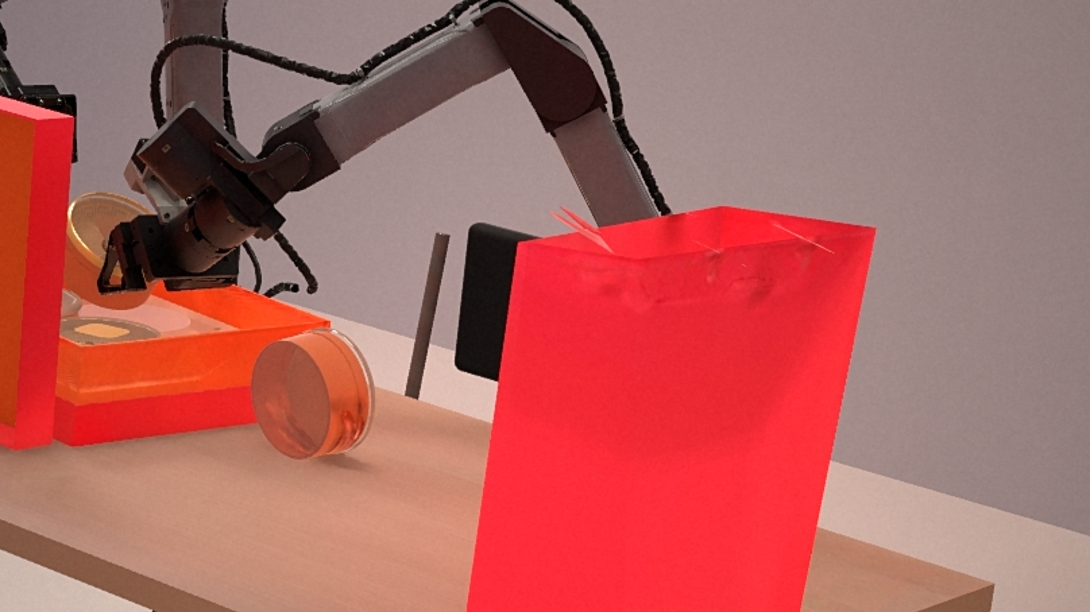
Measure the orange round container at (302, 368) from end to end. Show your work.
Actual span ≈ 10.8 cm
Edge pixels: (290, 337), (326, 454)
Span in the image = √((326 - 290)² + (454 - 337)²) = 122 px
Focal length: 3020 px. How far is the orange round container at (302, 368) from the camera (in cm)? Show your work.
Depth = focal length × actual span / span in the image = 3020 × 10.8 / 122 = 267.3 cm
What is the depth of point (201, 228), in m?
2.762
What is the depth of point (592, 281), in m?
2.113
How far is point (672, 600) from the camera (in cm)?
220.7
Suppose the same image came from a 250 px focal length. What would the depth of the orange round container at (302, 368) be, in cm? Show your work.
Depth = focal length × actual span / span in the image = 250 × 10.8 / 122 = 22.1 cm
